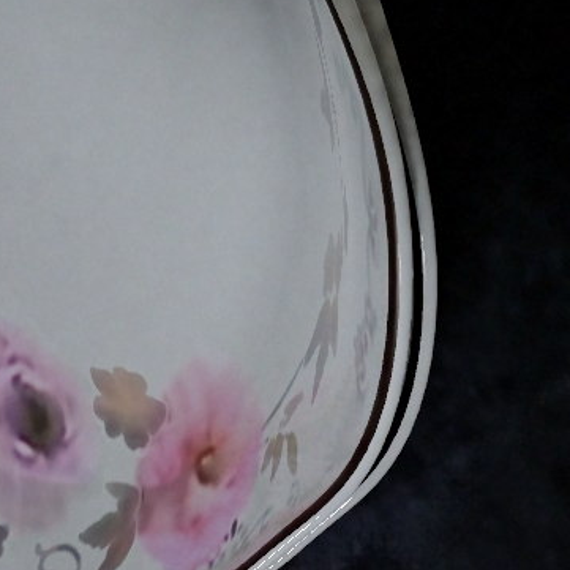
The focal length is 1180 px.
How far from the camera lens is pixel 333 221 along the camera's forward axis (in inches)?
6.41

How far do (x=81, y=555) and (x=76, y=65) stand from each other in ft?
0.302

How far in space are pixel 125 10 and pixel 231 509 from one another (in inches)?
3.26

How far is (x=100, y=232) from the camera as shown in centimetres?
21.3

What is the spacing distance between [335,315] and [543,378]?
0.038 m

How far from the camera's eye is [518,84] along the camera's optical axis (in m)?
0.165

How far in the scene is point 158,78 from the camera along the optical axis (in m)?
0.192

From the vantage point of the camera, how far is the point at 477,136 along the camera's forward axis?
0.172m

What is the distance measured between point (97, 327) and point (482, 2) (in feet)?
0.324

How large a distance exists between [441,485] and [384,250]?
7.8 centimetres

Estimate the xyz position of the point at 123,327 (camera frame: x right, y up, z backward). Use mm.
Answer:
(-30, -8, -218)

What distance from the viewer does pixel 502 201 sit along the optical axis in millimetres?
172

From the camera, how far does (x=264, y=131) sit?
18.0 centimetres

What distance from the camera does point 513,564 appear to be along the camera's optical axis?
0.189 meters

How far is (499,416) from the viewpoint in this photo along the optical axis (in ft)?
0.600

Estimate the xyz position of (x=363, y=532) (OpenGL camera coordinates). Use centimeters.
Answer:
(1.4, -4.5, -21.2)

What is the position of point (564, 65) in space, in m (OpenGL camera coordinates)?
(0.038, 0.030, -0.159)
